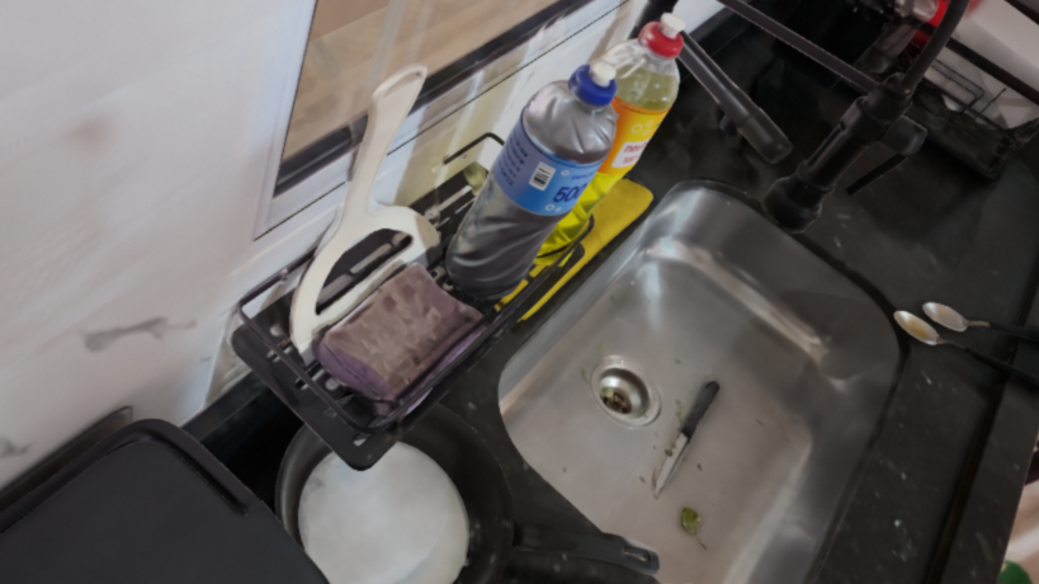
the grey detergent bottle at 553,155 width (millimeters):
64
